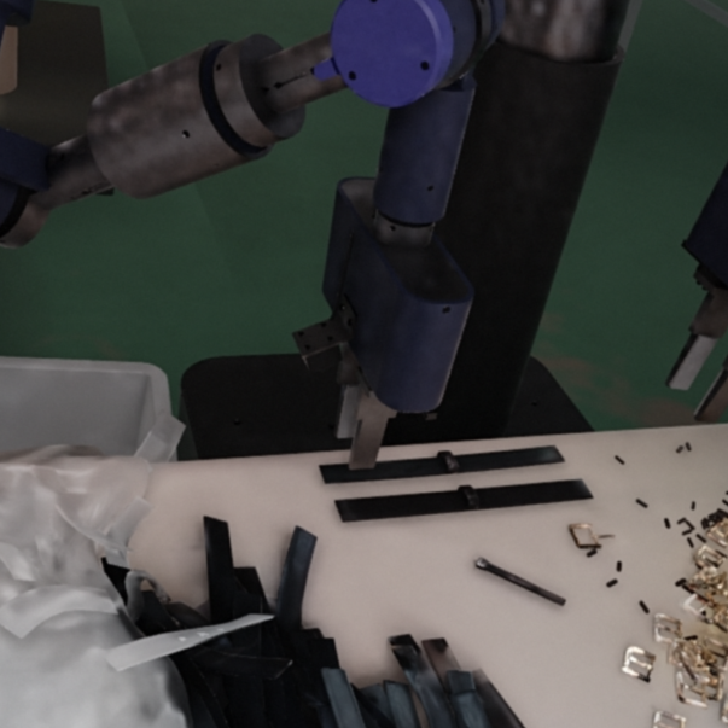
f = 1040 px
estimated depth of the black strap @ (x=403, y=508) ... 743 millimeters
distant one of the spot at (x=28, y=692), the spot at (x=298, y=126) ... the spot at (x=298, y=126)
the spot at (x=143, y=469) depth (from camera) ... 735 millimeters
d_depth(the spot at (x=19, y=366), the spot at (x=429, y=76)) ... 926 millimeters
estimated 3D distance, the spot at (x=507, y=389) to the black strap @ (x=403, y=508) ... 483 millimeters
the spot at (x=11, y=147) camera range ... 679 millimeters
